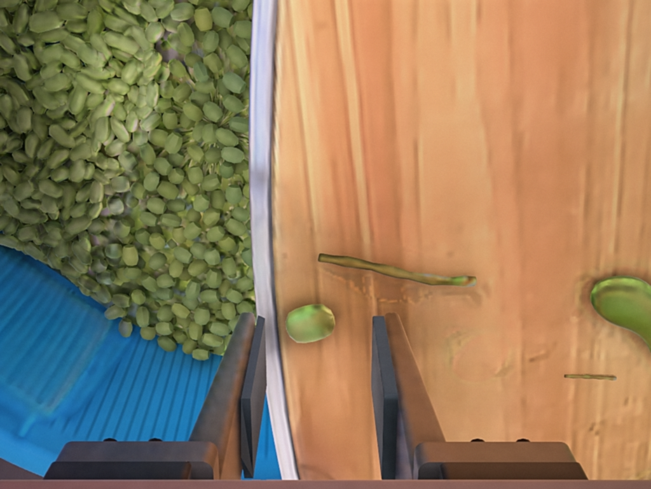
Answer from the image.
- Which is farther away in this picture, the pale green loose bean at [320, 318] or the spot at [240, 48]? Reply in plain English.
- The spot at [240, 48] is the more distant one.
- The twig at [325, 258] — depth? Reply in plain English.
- I'd estimate 20.9cm.
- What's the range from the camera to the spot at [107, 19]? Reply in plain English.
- It's about 46.3cm away.
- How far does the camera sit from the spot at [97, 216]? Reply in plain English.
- About 50.8cm.
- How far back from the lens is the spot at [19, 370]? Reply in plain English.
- 49.2cm or so.
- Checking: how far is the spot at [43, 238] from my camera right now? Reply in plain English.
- About 51.2cm.
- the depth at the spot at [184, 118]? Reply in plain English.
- About 49.0cm.
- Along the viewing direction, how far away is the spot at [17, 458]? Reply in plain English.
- About 46.6cm from the camera.
